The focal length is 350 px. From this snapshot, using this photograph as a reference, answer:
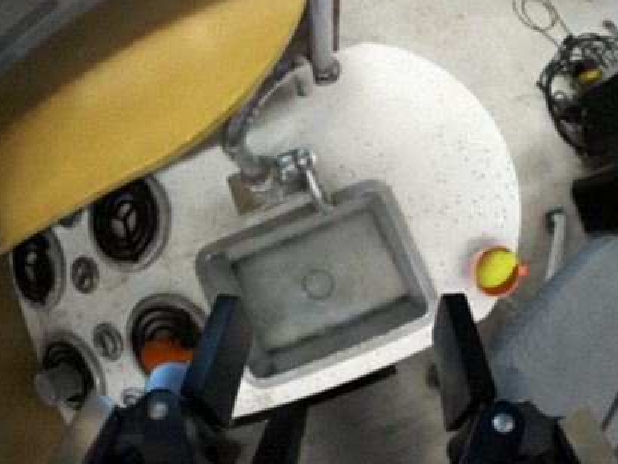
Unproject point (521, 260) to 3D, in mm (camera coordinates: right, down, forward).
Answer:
(623, 104, 900)

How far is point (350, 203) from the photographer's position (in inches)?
16.19

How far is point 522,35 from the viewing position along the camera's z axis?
92.0cm

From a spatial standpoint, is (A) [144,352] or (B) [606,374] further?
(B) [606,374]

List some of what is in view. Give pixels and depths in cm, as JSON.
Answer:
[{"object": "chair", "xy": [585, 326], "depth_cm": 45.4}, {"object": "grey cylinder", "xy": [54, 382], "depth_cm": 34.8}]

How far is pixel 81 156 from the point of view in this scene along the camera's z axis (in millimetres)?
164

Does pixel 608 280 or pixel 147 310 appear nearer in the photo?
pixel 147 310

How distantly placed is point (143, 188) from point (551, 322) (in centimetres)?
63.3

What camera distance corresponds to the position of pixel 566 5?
90.3cm

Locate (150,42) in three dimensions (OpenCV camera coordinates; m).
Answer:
(-0.094, -0.101, 0.163)

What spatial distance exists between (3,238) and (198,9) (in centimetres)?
19.0

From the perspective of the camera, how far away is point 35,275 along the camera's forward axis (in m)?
0.420

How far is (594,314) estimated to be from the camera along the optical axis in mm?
452

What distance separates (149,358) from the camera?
14.31 inches

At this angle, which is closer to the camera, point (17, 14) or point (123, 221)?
point (17, 14)

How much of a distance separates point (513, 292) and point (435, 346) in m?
0.987

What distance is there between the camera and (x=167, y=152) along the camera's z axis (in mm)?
158
